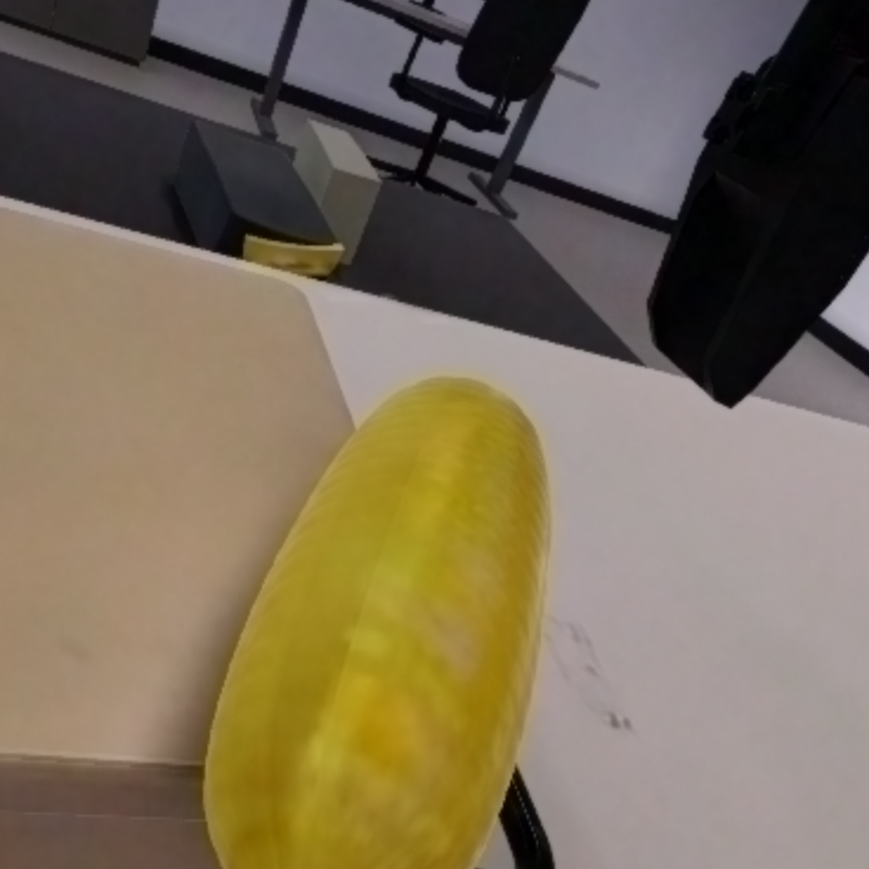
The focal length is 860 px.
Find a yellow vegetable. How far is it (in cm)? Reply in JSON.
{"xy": [395, 638], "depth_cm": 7.5}
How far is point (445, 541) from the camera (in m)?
0.088
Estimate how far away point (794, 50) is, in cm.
12.9
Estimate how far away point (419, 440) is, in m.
0.107
